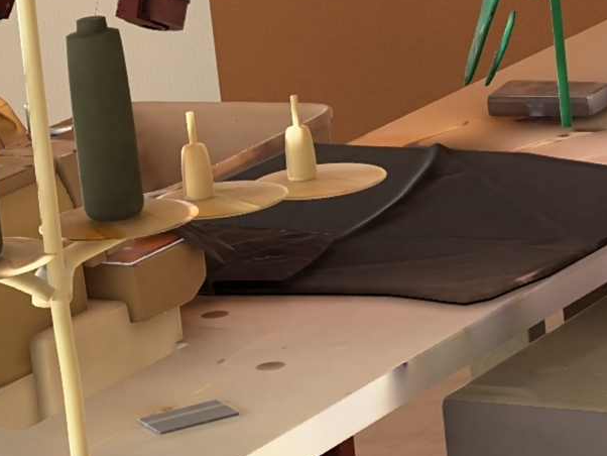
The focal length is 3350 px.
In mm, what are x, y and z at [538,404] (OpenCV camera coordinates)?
(206, 154, 2941)

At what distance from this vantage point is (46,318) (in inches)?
118.55

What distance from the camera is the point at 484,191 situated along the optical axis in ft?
11.655

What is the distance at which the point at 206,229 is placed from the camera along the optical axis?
3.470m

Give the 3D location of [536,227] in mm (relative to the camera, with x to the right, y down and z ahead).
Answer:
(235, -1, 3379)

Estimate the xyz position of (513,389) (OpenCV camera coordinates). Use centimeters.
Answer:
(18.7, 14.4, 298.4)

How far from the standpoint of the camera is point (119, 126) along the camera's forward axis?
8.926ft

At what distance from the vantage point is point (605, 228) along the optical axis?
334.6 cm

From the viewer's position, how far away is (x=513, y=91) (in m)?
3.960

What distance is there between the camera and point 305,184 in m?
2.937

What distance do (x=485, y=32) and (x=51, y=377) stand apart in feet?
3.061

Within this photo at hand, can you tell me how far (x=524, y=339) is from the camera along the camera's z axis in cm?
361.8

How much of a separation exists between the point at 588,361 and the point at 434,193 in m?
0.561

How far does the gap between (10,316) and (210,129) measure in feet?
3.997

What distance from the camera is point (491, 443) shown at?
117.01 inches
